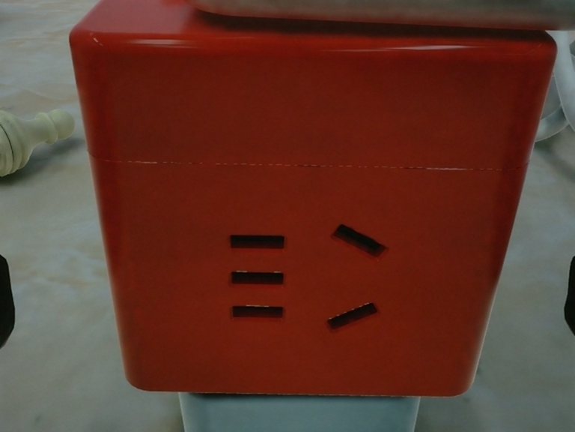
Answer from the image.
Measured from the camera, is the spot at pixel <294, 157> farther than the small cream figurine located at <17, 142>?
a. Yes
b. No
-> b.
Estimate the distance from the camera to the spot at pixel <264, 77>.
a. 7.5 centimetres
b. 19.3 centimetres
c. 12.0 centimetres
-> a.
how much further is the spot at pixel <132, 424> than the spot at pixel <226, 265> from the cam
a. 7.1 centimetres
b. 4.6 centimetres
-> b.
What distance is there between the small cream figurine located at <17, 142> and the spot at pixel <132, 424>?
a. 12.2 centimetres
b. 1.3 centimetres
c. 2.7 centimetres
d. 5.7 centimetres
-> a.
